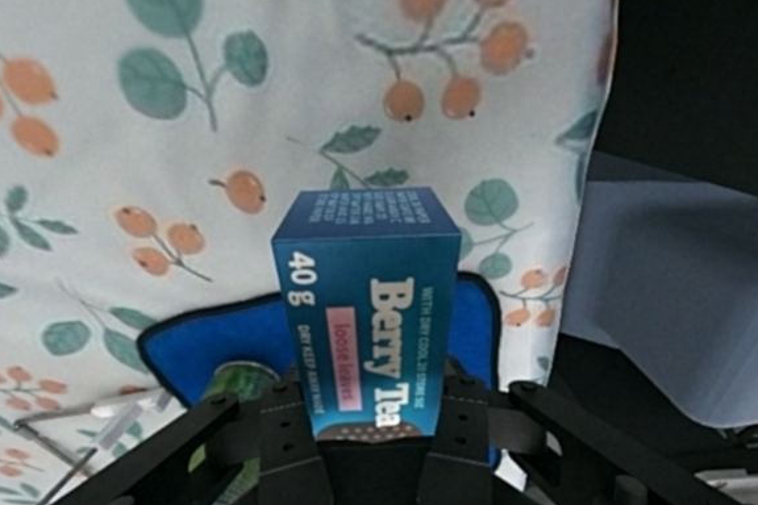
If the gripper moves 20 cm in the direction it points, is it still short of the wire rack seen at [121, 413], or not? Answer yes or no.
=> No
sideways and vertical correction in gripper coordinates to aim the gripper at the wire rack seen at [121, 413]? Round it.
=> Shift 20 cm to the left and 8 cm down.
